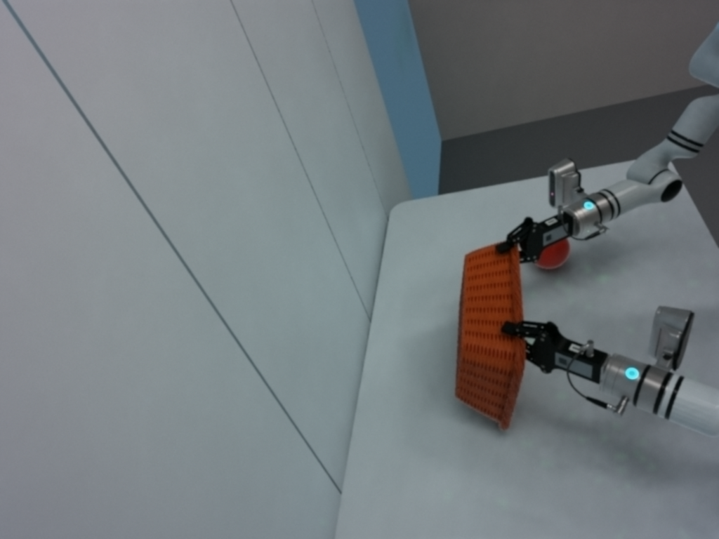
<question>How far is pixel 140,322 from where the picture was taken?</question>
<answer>50.2 centimetres.</answer>
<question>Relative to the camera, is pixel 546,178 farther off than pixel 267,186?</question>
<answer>Yes.</answer>
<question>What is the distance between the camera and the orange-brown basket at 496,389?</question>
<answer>81.8 centimetres.</answer>
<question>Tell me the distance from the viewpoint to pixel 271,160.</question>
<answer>83.2 centimetres.</answer>
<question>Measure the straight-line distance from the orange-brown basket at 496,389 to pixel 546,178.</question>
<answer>75.1 centimetres.</answer>
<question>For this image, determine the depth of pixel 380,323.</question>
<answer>117.2 centimetres.</answer>
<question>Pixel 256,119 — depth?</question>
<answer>80.3 centimetres.</answer>
